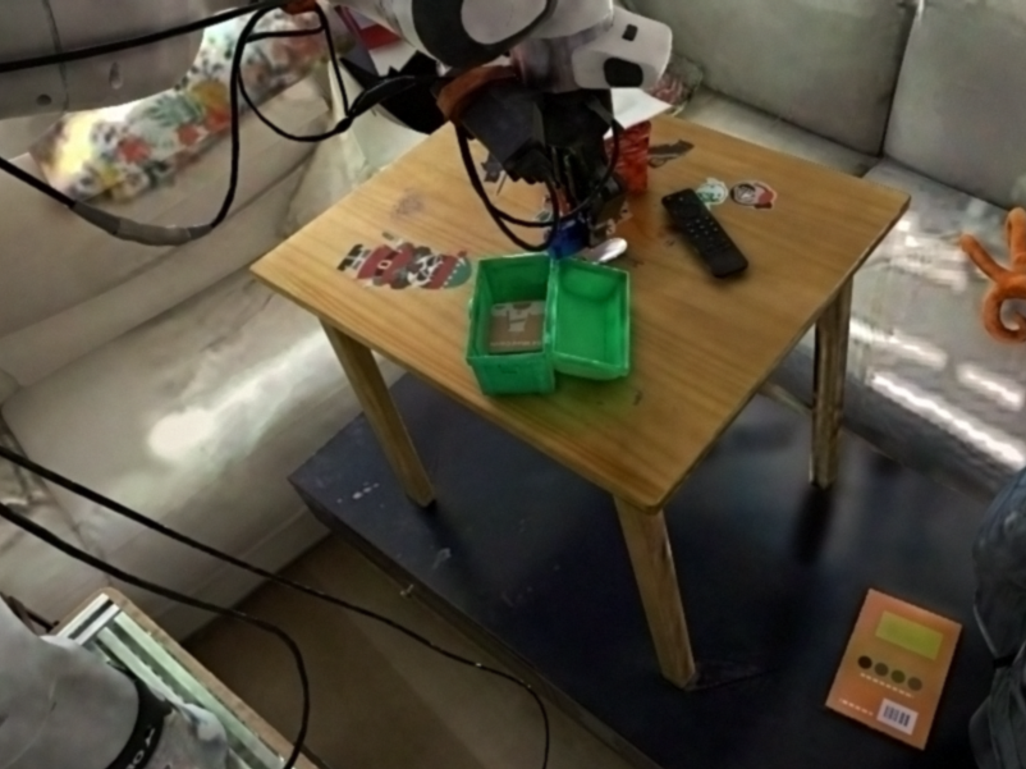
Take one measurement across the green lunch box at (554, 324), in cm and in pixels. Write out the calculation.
Real span ≈ 15.8 cm
Endpoints: (470, 324), (629, 324)
Span in pixels = 629 - 470 = 159 px
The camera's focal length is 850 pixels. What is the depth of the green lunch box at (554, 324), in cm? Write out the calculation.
Depth = focal length × real span / span in pixels = 850 × 15.8 / 159 = 84.5 cm
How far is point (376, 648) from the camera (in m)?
1.70
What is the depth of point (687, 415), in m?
0.80
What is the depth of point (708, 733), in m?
1.14
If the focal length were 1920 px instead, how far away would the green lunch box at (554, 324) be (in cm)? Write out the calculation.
Depth = focal length × real span / span in pixels = 1920 × 15.8 / 159 = 190.8 cm
